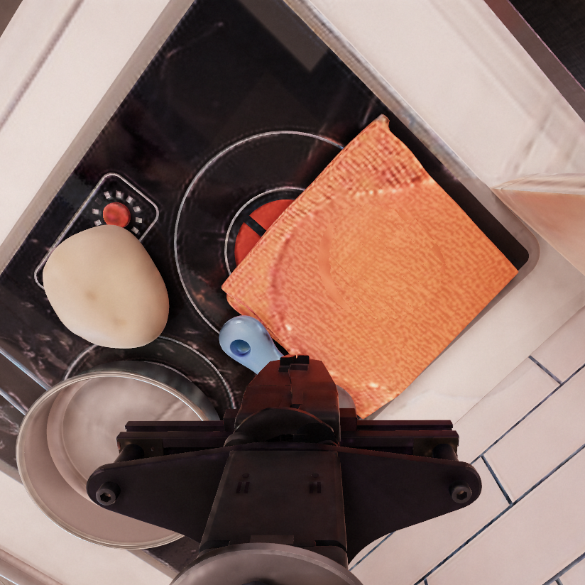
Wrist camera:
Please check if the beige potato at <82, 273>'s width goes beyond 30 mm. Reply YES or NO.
YES
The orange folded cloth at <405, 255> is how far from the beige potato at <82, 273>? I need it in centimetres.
Approx. 14.0 cm
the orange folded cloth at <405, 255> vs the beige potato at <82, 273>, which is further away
The orange folded cloth
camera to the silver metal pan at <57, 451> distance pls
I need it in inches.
Approx. 10.4 in
